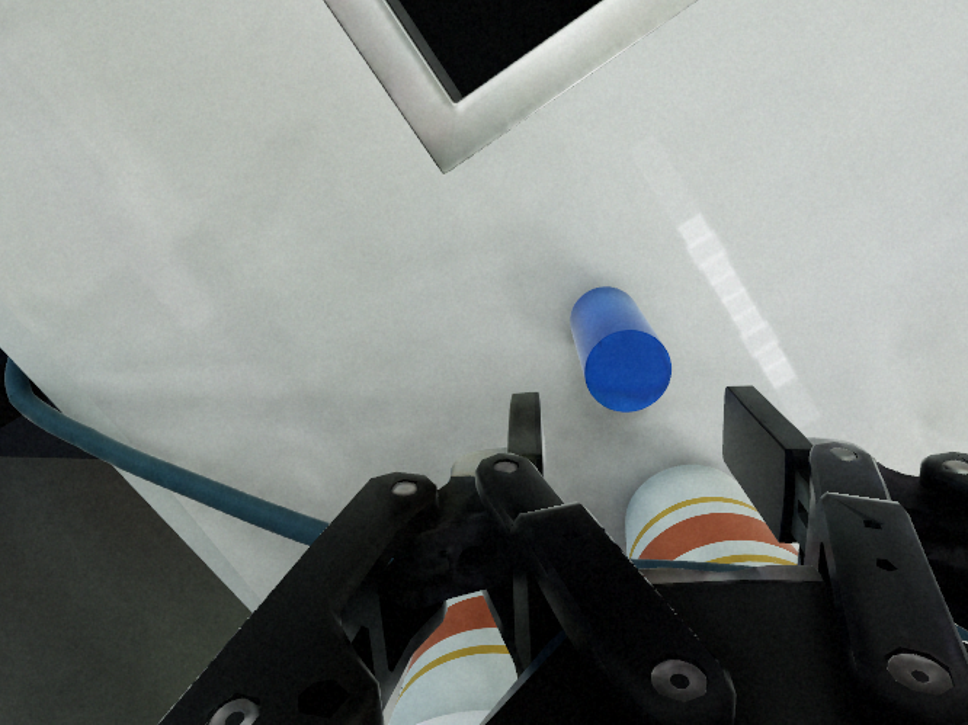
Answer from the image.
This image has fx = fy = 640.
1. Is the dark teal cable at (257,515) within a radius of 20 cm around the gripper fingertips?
yes
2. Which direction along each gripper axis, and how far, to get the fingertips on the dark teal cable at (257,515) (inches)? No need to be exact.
You'd move 5 in left, 2 in down and 1 in forward.
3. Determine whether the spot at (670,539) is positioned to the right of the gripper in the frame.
yes
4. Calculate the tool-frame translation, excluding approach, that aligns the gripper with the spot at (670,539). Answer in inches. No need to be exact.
To line the gripper up with the spot at (670,539) in its own frame, it should move 1 in right and 3 in down.
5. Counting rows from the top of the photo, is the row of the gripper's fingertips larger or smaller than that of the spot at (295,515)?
The row number is smaller for the gripper's fingertips.
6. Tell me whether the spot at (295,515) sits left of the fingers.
yes
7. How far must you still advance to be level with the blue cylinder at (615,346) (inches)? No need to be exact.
Looks like 2 in.
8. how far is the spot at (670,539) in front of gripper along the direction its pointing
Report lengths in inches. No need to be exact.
Roughly 2 in.
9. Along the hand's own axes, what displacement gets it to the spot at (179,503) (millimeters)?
The hand-frame displacement from the fingertips to the spot at (179,503) is 185 mm left, 90 mm down and 110 mm forward.
